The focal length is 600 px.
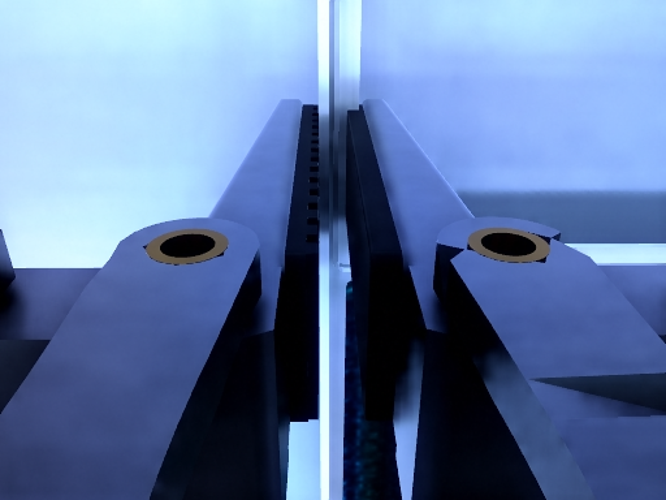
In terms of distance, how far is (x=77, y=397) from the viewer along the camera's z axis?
1.14 inches

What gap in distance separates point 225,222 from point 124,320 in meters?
0.015

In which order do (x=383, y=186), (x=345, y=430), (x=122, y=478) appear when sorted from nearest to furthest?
(x=122, y=478), (x=383, y=186), (x=345, y=430)

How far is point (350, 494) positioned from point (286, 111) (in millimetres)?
94

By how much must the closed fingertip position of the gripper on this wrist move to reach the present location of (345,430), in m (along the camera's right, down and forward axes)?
(0.003, 0.058, 0.022)

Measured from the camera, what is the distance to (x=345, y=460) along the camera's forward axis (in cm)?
13.9

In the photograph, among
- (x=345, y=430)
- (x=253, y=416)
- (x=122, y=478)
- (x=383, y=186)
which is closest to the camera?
(x=122, y=478)

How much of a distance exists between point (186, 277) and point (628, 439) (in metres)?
0.027

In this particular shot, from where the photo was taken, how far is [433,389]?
45mm

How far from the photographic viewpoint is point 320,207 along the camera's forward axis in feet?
0.353

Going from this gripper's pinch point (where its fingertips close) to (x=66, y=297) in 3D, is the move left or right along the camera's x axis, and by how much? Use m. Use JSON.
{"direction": "left", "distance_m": 0.021}

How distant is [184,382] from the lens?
0.099 feet

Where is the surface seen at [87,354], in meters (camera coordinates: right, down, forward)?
(-0.013, 0.006, 0.032)

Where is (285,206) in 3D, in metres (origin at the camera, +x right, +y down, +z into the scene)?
(-0.005, -0.005, 0.065)

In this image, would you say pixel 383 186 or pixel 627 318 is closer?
pixel 627 318

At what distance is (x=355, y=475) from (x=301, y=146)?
0.089 m

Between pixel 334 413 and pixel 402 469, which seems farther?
pixel 334 413

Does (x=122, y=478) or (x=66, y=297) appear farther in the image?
(x=66, y=297)

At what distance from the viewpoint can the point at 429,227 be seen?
0.192 feet

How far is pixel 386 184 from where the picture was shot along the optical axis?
0.071 metres

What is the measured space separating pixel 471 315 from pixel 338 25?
0.242ft

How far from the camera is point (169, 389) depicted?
0.030 meters

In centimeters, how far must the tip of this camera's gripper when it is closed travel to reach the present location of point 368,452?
6.9

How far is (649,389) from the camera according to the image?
0.031 m

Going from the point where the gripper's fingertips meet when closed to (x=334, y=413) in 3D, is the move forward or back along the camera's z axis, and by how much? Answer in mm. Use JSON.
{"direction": "forward", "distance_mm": 23}

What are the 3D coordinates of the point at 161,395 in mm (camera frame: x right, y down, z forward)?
(-8, 7, 29)
